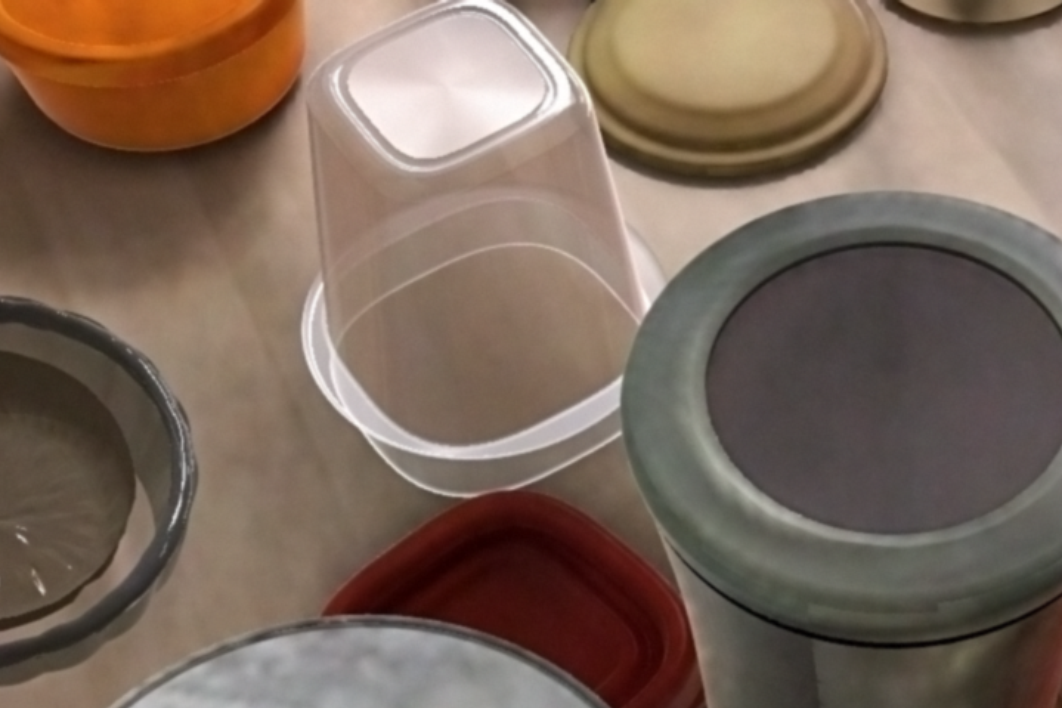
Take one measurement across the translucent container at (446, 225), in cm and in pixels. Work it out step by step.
True span ~ 9.7 cm
Endpoints: (366, 34), (550, 472)
Span in pixels = sqrt((550 - 366)**2 + (472 - 34)**2) = 475 px
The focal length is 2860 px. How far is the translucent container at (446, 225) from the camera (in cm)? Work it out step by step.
Distance from the camera = focal length * true span / span in pixels = 2860 * 9.7 / 475 = 58.4 cm
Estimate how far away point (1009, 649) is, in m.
0.328
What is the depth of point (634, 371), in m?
0.337
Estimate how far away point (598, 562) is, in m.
0.563
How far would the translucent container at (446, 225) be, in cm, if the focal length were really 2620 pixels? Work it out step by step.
Distance from the camera = focal length * true span / span in pixels = 2620 * 9.7 / 475 = 53.5 cm
